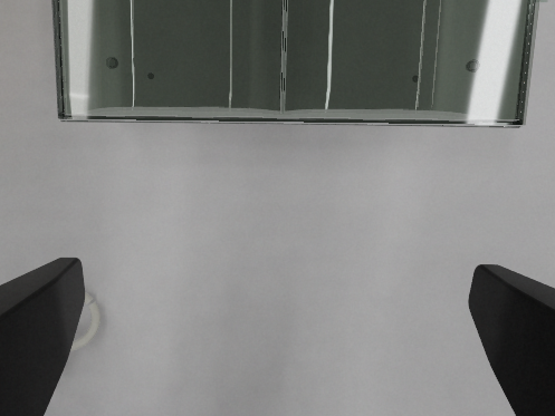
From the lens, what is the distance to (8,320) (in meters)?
0.079

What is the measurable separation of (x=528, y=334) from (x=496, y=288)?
0.039ft

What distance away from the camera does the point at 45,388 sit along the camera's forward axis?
92 mm

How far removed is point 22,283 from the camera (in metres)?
0.091

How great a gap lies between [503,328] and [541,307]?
0.012m

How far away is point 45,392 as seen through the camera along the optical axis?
0.301ft

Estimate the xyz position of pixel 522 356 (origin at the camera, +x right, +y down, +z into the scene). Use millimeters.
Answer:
(43, 26, 96)

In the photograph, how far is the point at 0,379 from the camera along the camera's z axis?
0.077m

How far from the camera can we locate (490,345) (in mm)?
106

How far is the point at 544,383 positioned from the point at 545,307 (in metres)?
0.013

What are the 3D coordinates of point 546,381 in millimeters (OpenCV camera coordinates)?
(44, 29, 91)

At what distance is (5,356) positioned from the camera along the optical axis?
0.078 m

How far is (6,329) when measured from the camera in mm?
78

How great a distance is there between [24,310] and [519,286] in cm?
8.6

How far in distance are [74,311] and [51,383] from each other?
0.015 m

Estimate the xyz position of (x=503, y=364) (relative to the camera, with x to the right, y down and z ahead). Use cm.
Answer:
(4.2, 2.9, 10.2)

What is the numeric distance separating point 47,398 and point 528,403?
0.278 ft

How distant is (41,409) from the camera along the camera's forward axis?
0.299 ft
